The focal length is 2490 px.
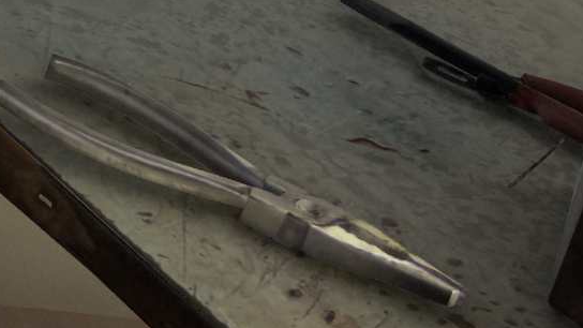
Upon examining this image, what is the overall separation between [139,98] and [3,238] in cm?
157.2

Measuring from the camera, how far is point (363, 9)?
0.875m

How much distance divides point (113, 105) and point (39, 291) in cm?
150.6

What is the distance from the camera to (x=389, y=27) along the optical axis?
87.1 cm

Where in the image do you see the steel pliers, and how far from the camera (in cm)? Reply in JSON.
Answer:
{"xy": [332, 234], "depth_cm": 70.8}

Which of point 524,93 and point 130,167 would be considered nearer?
point 130,167

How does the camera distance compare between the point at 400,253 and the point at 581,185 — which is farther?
the point at 581,185

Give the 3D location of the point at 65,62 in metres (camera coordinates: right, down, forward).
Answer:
(-0.068, -0.031, 0.751)

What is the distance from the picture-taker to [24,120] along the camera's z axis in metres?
0.717

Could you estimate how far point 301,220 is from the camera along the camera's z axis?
2.328ft

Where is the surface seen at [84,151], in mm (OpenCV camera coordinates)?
(-59, -4, 712)

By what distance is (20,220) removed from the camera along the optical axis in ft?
7.683

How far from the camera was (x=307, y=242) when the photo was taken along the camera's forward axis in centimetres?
71.0

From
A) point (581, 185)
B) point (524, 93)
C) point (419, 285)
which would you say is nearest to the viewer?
point (419, 285)

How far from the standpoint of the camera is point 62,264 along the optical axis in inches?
90.39

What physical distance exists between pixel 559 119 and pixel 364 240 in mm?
157

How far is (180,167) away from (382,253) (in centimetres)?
6.3

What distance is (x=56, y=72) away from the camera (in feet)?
2.462
